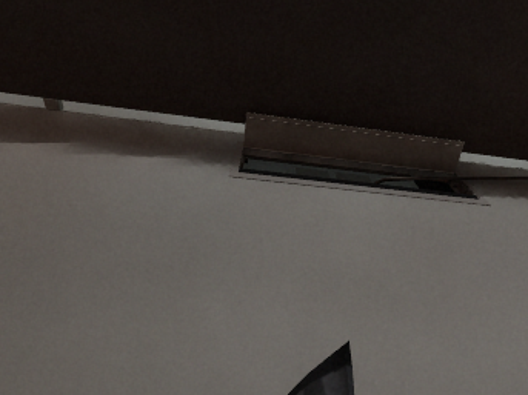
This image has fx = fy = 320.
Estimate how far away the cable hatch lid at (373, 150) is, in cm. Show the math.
Physical span ≈ 36.9 cm
Endpoints: (244, 133), (458, 162)
Span in pixels = √((458 − 244)² + (162 − 133)²) = 216 px
Depth = focal length × physical span ÷ span in pixels = 320 × 36.9 ÷ 216 = 54.7 cm
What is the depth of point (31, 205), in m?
0.334
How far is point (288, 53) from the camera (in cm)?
48.1
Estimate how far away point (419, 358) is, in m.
0.256
